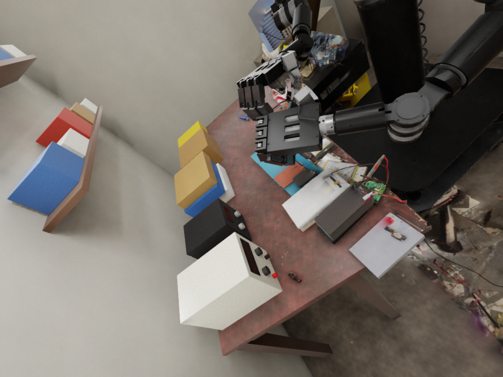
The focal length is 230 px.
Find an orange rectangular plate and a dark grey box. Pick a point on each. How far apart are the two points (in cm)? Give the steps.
Orange rectangular plate: pixel (291, 171), depth ≈ 76.9 cm
Dark grey box: pixel (339, 217), depth ≈ 56.4 cm
Gap across the image ≈ 15.0 cm
Depth gap = 76.9 - 56.4 = 20.5 cm
Distance = √(gap across the image² + depth gap²) = √(15.0² + 20.5²) = 25.4 cm
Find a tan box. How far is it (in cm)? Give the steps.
Pixel: (186, 190)
Opposite edges: (175, 195), (211, 164)
Apparent span = √((211 - 175)² + (195 - 164)²) = 48 px
Actual span ≈ 18.5 cm
Depth = focal length · actual span / apparent span = 230 · 18.5 / 48 = 88.6 cm
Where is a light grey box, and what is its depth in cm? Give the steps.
Pixel: (372, 253)
Opposite edges: (364, 264), (408, 224)
Apparent span = √((408 - 364)² + (264 - 224)²) = 59 px
Actual span ≈ 13.1 cm
Depth = focal length · actual span / apparent span = 230 · 13.1 / 59 = 51.1 cm
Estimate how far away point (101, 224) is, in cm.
82.3
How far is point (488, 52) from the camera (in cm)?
40.4
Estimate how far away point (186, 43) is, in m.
1.623
